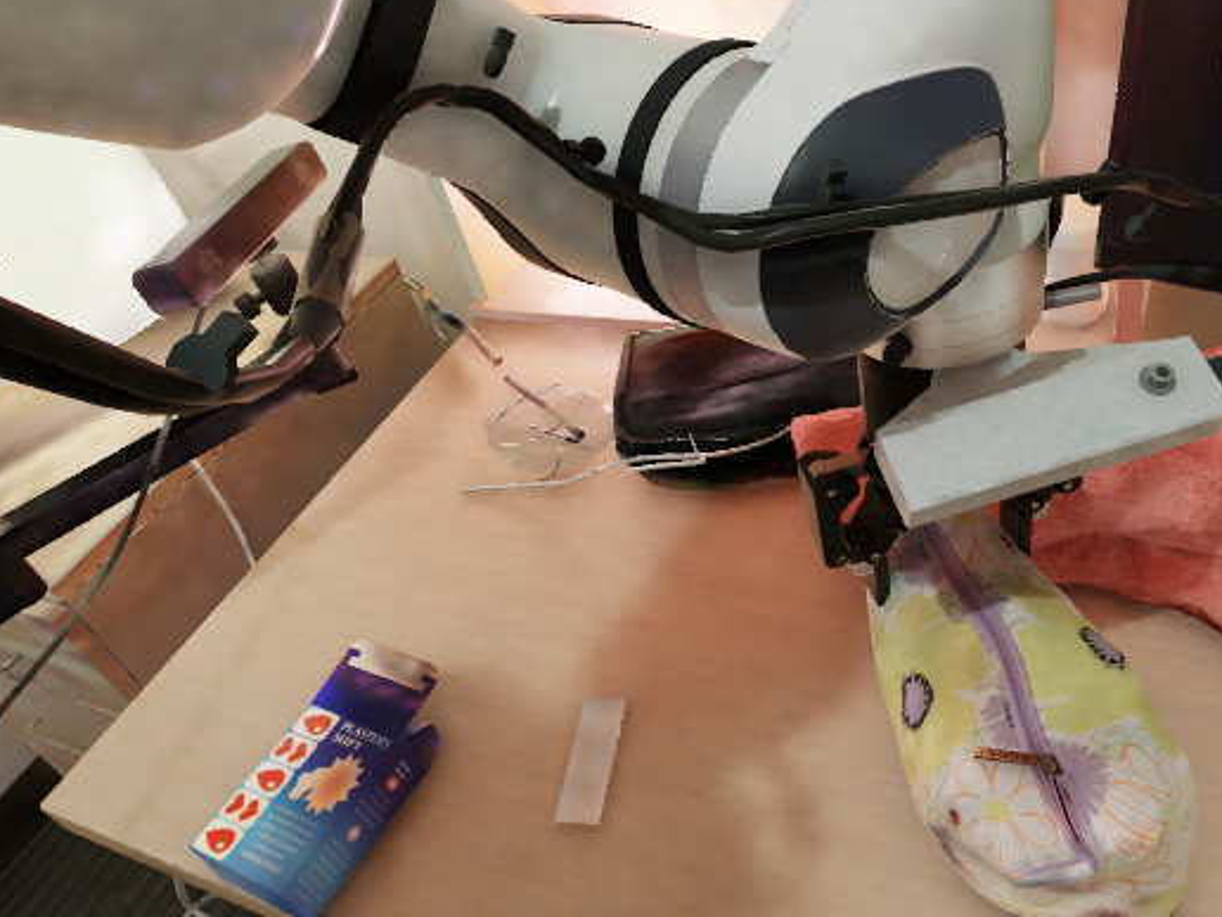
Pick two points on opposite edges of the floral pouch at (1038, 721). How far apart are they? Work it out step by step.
Actual size ≈ 12.1 cm
Edges: (914, 798), (1129, 666)
Size in pixels = √((1129 − 914)² + (798 − 666)²) = 252 px
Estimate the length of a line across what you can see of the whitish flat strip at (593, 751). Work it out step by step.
Actual size ≈ 8.2 cm
Edges: (576, 824), (607, 699)
Size in pixels = √((607 − 576)² + (824 − 699)²) = 129 px
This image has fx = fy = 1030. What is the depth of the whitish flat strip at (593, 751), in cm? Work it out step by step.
Distance = focal length × actual size / size in pixels = 1030 × 8.2 / 129 = 65.5 cm
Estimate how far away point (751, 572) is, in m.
0.71
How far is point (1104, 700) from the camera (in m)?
0.47
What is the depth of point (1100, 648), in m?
0.49
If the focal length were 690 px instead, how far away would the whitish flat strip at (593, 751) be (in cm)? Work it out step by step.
Distance = focal length × actual size / size in pixels = 690 × 8.2 / 129 = 43.9 cm
